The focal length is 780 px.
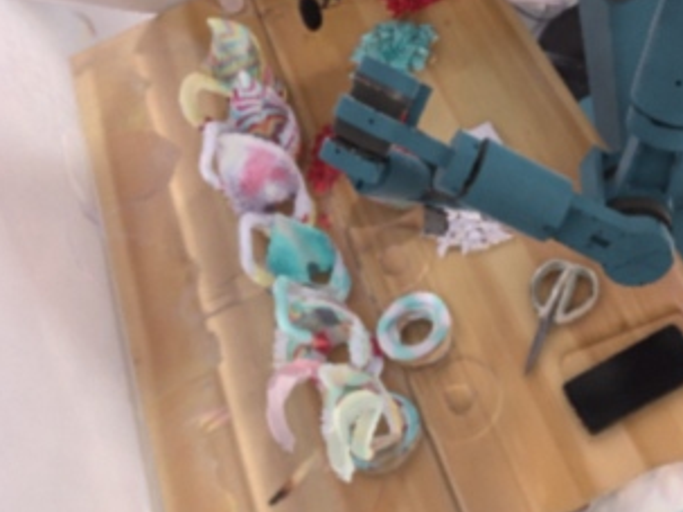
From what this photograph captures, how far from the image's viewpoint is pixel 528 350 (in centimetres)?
98.5

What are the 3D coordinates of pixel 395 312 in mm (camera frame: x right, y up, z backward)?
(75, -77, -1052)

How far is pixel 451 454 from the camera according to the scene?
95.3cm

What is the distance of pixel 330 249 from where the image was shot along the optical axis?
1113 mm

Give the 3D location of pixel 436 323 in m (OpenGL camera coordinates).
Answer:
(0.126, -0.089, -1.019)

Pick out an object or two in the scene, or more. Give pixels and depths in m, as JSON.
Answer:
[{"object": "multicoloured paper swan", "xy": [249, 113], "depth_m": 1.303}, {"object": "turquoise paper swan", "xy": [307, 249], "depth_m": 1.150}, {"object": "black smartphone", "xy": [630, 386], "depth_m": 0.897}]

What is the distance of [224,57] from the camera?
136.8 centimetres

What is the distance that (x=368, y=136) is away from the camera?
70.3 centimetres

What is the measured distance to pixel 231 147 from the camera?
116.6 centimetres

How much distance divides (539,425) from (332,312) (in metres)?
0.310

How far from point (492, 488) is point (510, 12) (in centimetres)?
79.3

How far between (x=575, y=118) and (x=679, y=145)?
0.457 meters

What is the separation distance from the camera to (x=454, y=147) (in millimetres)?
725

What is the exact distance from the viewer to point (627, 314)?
3.141ft
